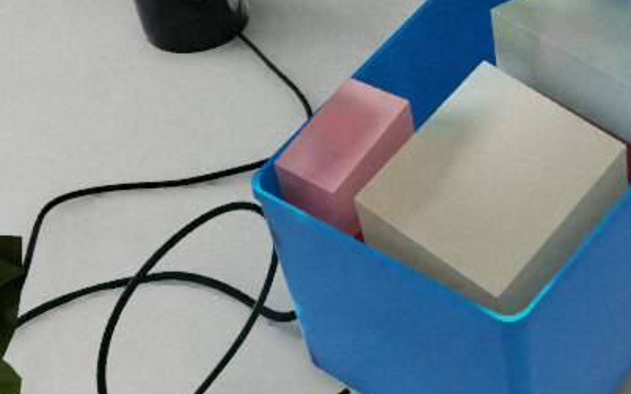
[INFO] further back: the black cable at (223, 173) or pixel (468, 179): The black cable at (223, 173)
[INFO] further back: pixel (385, 101) or pixel (16, 269): Pixel (385, 101)
[INFO] further back: pixel (189, 215) or pixel (207, 379): Pixel (189, 215)
[INFO] further back: pixel (168, 234) or pixel (295, 281): Pixel (168, 234)
[INFO] pixel (468, 179) distance from the black cable at (223, 173): 0.30 m
